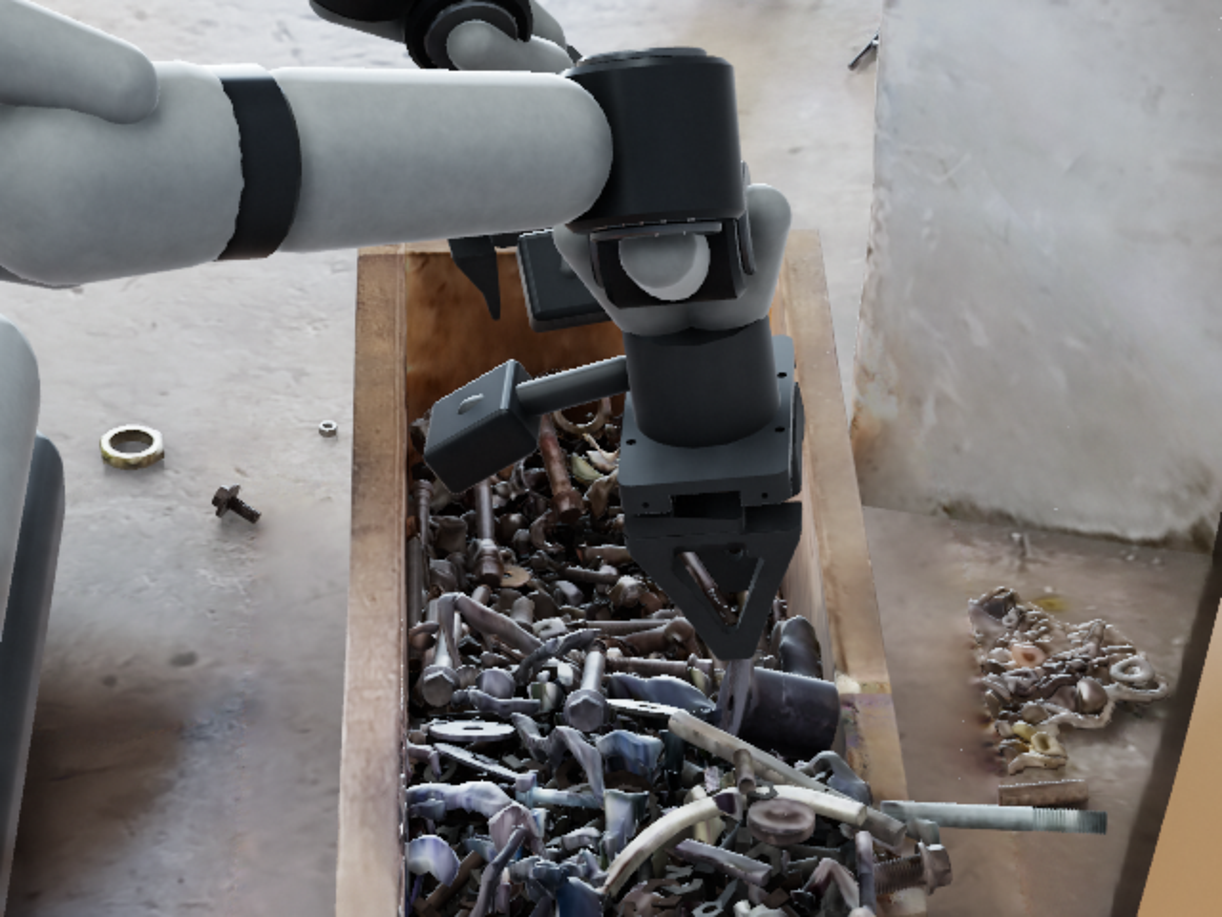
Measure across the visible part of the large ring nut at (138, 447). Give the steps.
Actual size ≈ 3.6 cm
Edges: (99, 447), (163, 447)
Apparent size = 163 − 99 = 64 px
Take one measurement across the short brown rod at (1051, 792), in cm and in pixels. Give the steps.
Actual size ≈ 4.6 cm
Edges: (996, 797), (1088, 790)
Apparent size = √((1088 − 996)² + (797 − 790)²) = 92 px
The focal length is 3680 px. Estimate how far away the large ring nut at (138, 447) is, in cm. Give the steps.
Distance = focal length × actual size / apparent size = 3680 × 3.6 / 64 = 207.0 cm
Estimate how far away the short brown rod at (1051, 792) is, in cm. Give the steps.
Distance = focal length × actual size / apparent size = 3680 × 4.6 / 92 = 184.0 cm
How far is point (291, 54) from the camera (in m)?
2.50
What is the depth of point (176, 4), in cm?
256.0
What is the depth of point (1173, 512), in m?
2.00
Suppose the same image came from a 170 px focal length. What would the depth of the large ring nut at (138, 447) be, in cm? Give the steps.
Distance = focal length × actual size / apparent size = 170 × 3.6 / 64 = 9.6 cm
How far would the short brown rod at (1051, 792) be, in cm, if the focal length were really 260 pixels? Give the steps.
Distance = focal length × actual size / apparent size = 260 × 4.6 / 92 = 13.0 cm
